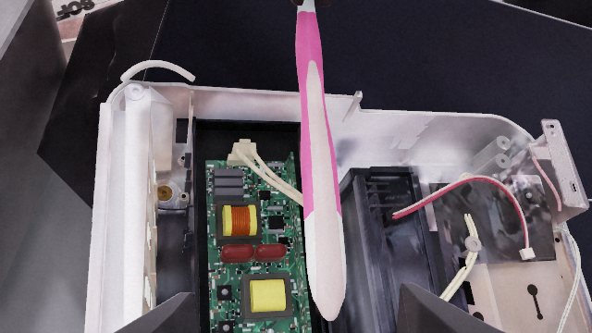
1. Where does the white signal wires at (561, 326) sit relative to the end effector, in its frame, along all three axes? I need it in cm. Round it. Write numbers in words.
Right thirteen centimetres; down nine centimetres; forward eleven centimetres.
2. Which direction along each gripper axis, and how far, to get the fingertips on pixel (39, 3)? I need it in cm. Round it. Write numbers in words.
Left nineteen centimetres; up four centimetres; forward thirty-one centimetres.
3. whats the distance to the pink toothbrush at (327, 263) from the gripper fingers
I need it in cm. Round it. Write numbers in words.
Three centimetres.
